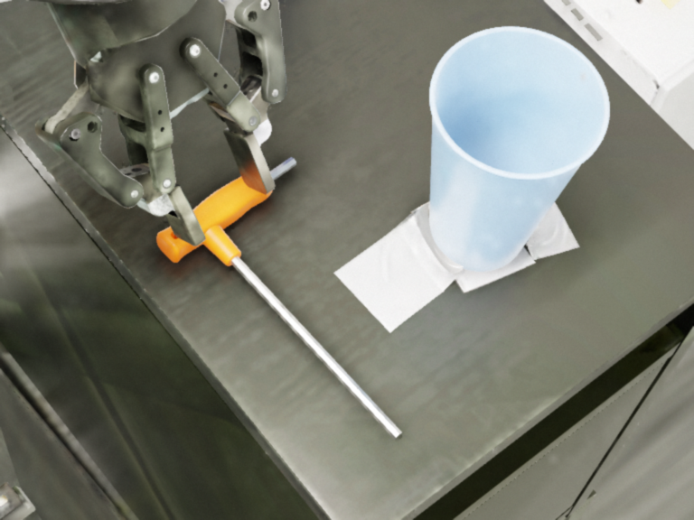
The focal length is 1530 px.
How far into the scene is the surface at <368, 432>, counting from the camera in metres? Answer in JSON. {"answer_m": 0.821}
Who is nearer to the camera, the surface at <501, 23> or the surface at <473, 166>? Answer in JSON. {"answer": "surface at <473, 166>"}
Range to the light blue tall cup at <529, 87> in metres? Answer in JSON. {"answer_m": 0.817}
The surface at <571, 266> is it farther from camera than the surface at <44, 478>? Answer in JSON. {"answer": false}
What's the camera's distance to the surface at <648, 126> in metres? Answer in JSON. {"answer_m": 0.929}
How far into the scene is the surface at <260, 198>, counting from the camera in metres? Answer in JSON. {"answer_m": 0.872}
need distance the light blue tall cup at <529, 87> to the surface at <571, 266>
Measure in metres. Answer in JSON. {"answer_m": 0.119}
